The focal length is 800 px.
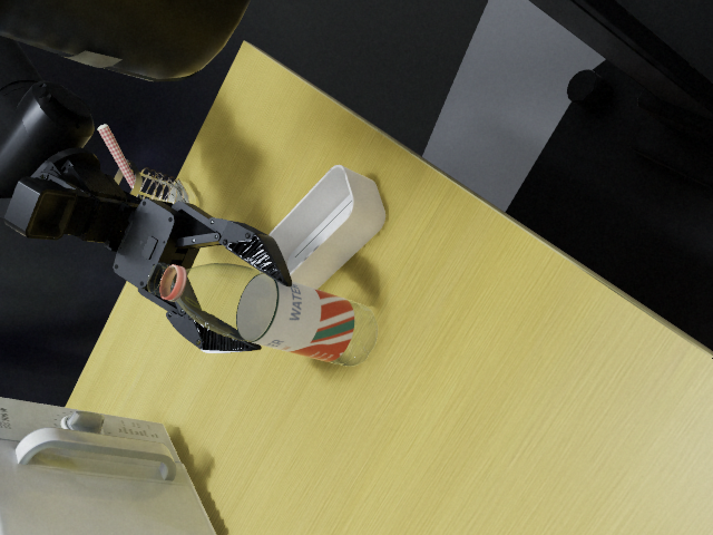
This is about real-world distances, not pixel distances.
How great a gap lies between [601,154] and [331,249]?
1.856ft

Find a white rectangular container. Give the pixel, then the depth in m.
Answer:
(302,239), 0.907 m

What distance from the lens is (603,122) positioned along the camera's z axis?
121.5 centimetres

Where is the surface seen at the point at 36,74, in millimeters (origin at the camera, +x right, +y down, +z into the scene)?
(-350, -211, 877)

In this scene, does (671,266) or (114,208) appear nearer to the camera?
(114,208)

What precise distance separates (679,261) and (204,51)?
0.75 meters

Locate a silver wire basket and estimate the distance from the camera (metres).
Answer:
(181, 187), 1.177 metres

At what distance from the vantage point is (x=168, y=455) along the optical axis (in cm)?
89.4

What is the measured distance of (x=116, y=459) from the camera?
89.2 centimetres

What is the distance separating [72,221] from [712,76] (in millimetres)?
669

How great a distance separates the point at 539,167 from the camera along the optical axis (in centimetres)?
128.6

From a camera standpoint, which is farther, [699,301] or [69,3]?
[699,301]

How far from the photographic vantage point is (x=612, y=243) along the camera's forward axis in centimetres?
114.7

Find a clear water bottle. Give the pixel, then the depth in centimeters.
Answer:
(301, 331), 72.2 centimeters

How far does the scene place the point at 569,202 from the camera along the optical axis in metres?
1.22

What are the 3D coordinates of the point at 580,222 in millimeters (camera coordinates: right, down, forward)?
(335, -67, 1197)

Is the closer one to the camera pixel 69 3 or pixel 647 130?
pixel 69 3

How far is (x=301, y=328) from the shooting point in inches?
28.36

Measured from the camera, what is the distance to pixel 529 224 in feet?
4.17

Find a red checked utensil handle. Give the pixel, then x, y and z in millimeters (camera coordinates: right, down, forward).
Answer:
[108, 142], at (-337, -170, 1091)

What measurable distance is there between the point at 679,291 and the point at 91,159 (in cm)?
74.4
